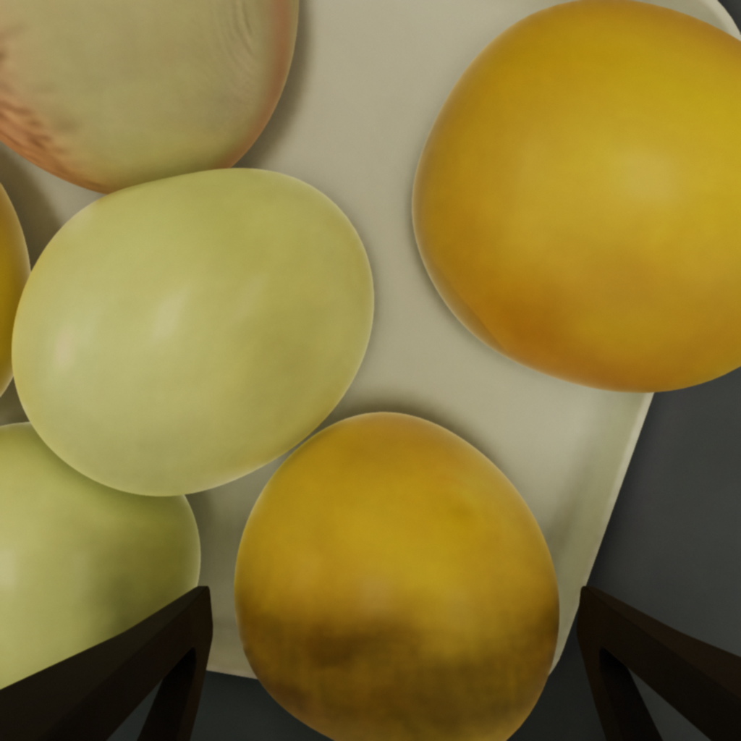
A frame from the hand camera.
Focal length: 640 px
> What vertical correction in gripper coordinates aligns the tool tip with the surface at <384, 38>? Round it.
Move the gripper 14cm up.
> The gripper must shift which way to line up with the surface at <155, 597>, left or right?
Left, that's it.
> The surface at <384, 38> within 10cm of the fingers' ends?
No.
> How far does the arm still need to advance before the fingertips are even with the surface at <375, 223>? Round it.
Approximately 5cm.
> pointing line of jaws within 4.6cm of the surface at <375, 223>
No.
